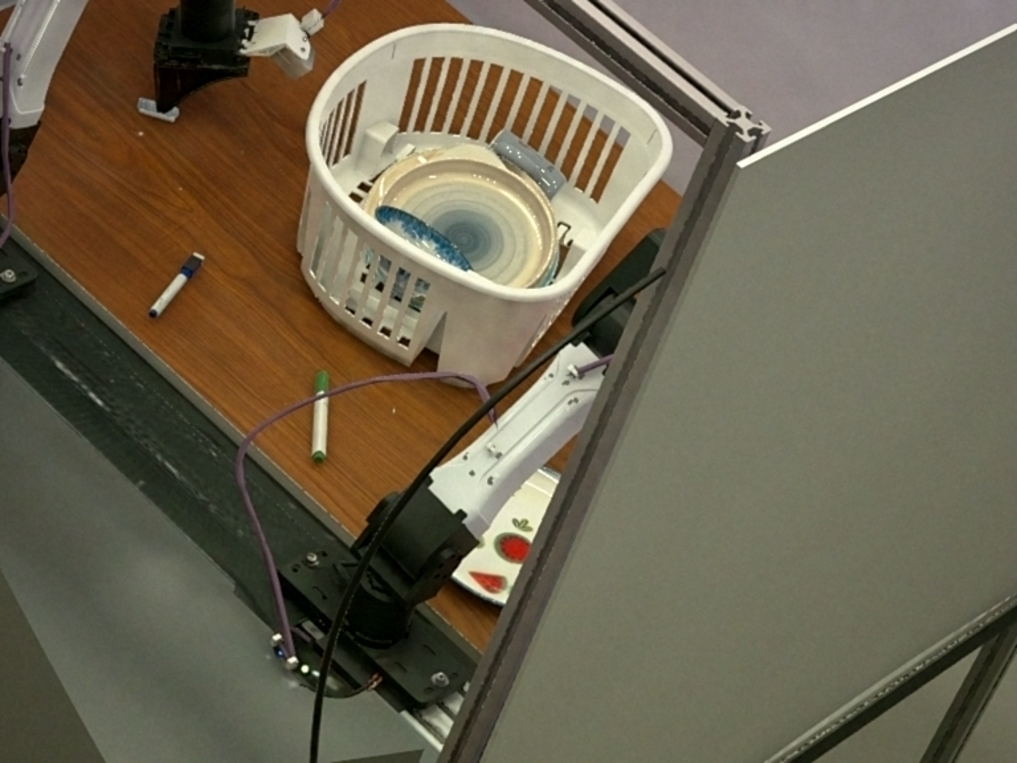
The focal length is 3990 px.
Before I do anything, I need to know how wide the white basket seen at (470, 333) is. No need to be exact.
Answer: 0.3 meters.
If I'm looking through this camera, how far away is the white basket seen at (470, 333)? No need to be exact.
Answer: 3.9 meters.
